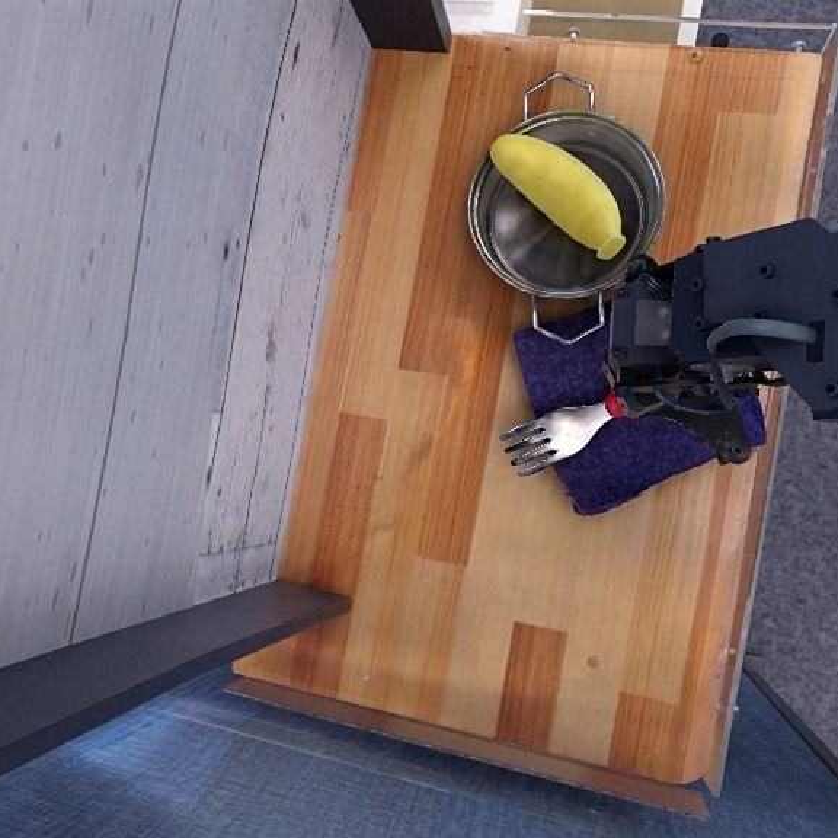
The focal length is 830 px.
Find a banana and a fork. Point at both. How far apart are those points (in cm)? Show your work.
Banana: pixel (543, 185), depth: about 43.6 cm
Fork: pixel (581, 419), depth: about 43.1 cm
Offset across the image: about 12.5 cm
Depth offset = 43.6 - 43.1 = 0.5 cm
Distance = sqrt(offset across the image^2 + depth offset^2) = sqrt(12.5^2 + 0.5^2) = 12.5 cm
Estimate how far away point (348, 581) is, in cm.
47.9
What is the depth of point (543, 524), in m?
0.457
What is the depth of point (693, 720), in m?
0.432
